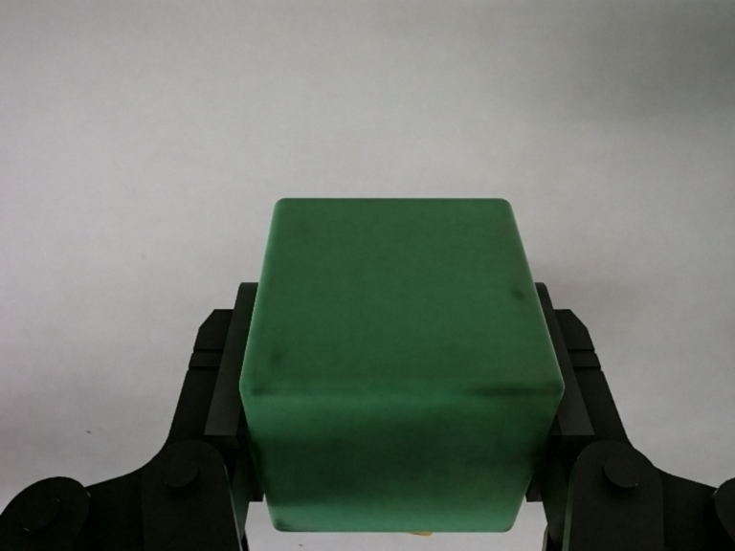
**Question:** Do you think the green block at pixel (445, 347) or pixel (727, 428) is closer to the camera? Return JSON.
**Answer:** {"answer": "green block at pixel (445, 347)"}

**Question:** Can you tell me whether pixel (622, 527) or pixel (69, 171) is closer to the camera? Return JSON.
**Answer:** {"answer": "pixel (622, 527)"}

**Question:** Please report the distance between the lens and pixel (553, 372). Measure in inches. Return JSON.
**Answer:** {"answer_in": 3.4}

